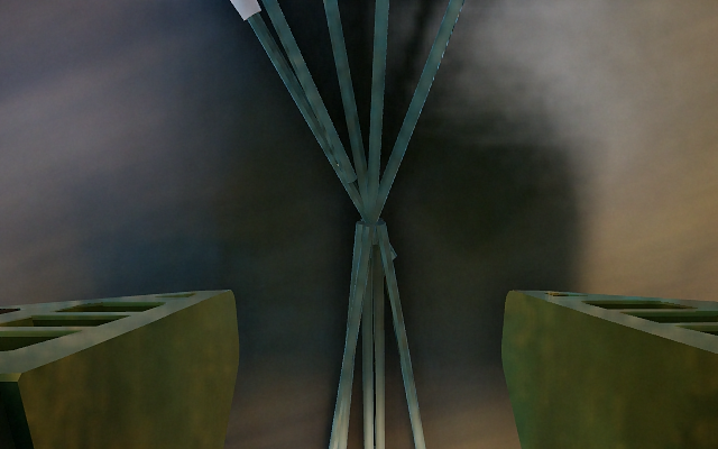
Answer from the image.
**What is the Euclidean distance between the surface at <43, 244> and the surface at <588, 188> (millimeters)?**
Measured in 3D, the distance from the surface at <43, 244> to the surface at <588, 188> is 108 millimetres.

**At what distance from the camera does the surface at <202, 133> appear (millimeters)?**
In this image, the depth of the surface at <202, 133> is roughly 99 millimetres.

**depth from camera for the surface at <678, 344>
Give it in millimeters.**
The surface at <678, 344> sits 41 millimetres from the camera.

